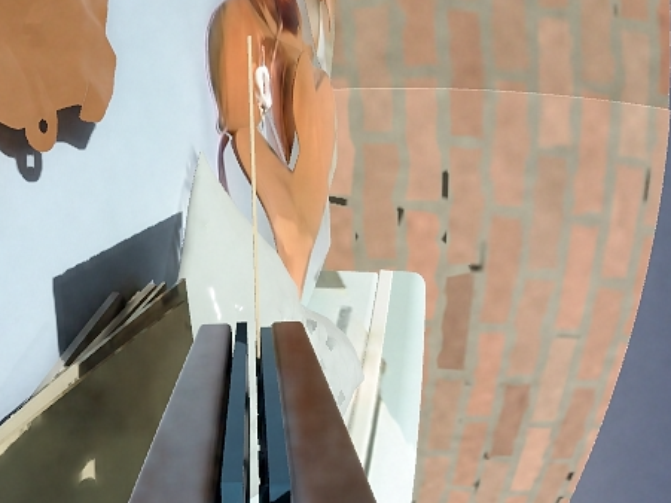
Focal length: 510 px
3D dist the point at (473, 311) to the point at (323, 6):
64 cm.
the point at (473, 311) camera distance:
100 cm.
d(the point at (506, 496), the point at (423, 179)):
86 cm.
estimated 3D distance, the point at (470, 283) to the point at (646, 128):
46 cm.
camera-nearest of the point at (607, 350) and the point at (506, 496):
The point at (607, 350).
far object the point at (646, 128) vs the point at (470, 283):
The point at (470, 283).
